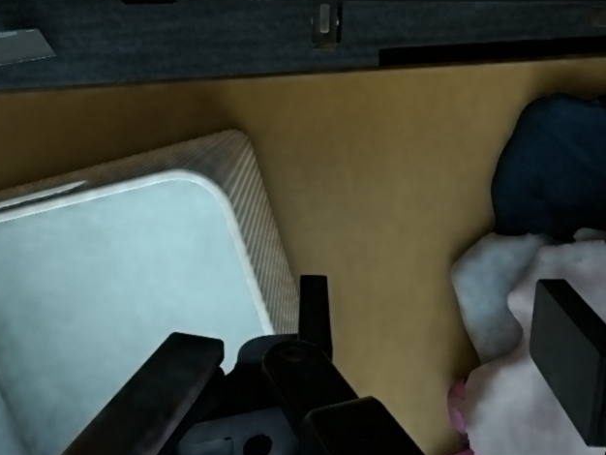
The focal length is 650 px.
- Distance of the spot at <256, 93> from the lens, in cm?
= 47.9
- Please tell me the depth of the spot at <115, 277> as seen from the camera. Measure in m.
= 0.532
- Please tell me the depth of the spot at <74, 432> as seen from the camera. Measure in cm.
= 58.4
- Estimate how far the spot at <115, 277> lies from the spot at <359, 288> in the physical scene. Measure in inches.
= 7.7
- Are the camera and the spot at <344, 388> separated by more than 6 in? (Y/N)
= N
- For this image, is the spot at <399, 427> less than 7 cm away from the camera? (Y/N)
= N
